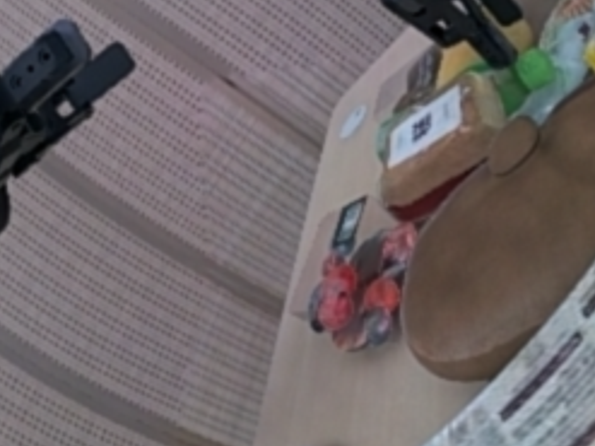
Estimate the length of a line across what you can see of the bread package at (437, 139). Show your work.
True size ≈ 10.5 cm
Opposite edges: (381, 176), (500, 99)
Apparent size = √((500 − 381)² + (176 − 99)²) = 142 px
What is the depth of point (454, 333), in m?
0.199
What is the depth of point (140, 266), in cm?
110.0
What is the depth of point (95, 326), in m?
0.965
